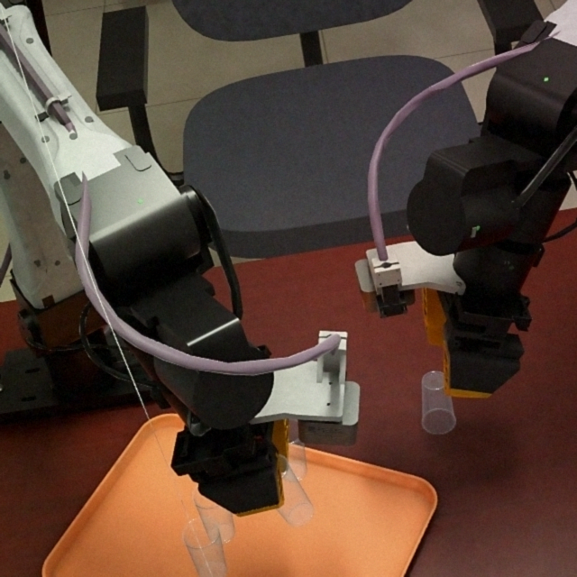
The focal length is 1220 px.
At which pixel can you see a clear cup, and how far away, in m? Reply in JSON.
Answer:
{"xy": [445, 419], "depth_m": 1.102}

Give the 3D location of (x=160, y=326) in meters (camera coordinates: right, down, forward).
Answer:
(-0.080, 0.024, 0.766)

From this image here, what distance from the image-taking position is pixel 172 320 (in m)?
0.753

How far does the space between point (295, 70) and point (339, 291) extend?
95.3cm

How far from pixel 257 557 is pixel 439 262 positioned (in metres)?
0.297

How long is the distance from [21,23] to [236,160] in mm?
1114

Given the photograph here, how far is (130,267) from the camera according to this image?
766mm

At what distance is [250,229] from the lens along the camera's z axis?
1.820m

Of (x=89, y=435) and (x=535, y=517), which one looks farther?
(x=89, y=435)

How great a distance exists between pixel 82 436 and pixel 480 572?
409 millimetres

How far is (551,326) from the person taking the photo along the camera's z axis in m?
1.196

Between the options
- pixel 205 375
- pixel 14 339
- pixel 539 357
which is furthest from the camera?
pixel 14 339

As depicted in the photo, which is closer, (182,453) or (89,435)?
(182,453)

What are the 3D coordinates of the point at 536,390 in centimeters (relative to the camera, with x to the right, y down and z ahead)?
(23.1, 9.5, 113.5)

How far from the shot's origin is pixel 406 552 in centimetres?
101.4

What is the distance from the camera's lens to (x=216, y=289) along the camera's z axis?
1.314 m

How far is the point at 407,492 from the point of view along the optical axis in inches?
41.81

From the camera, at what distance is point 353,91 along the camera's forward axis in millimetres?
2071
